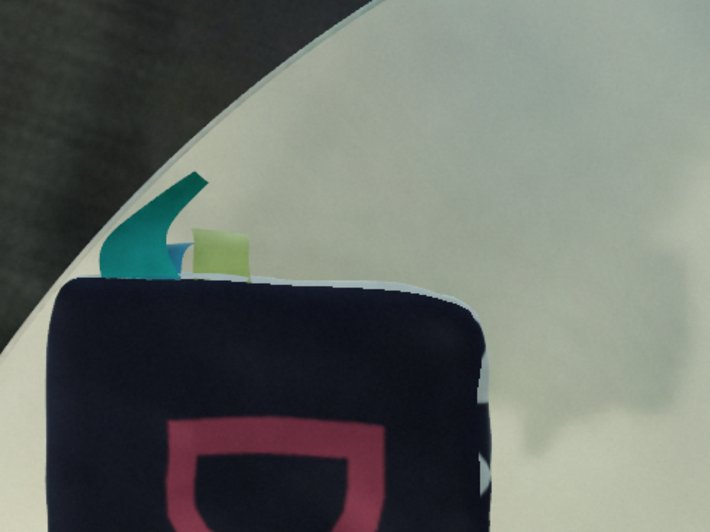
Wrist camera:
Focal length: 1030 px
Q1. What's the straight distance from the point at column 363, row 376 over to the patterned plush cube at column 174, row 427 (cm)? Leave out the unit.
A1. 3.5

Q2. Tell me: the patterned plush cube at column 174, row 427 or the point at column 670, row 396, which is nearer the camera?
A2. patterned plush cube at column 174, row 427

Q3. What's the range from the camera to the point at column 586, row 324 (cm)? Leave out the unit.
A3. 35.9

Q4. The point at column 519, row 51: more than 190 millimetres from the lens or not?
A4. Yes.

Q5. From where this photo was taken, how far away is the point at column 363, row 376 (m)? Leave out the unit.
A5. 0.186

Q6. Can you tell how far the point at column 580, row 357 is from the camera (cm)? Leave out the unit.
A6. 35.7

